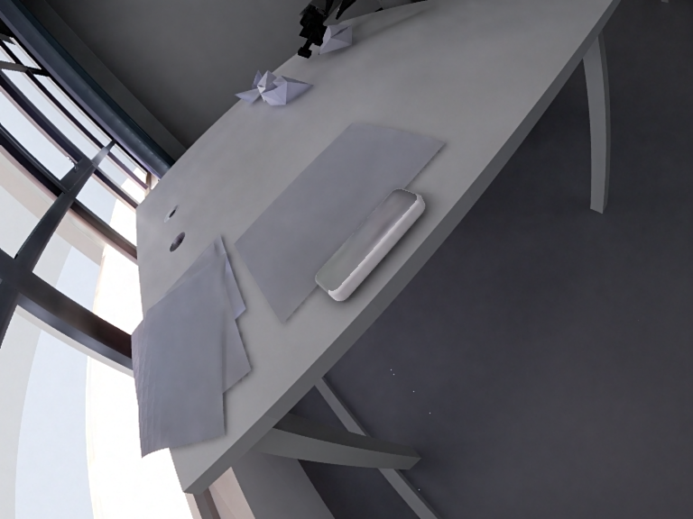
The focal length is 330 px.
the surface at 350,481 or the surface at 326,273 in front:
surface at 326,273
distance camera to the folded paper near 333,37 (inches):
33.2
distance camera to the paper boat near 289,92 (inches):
30.6
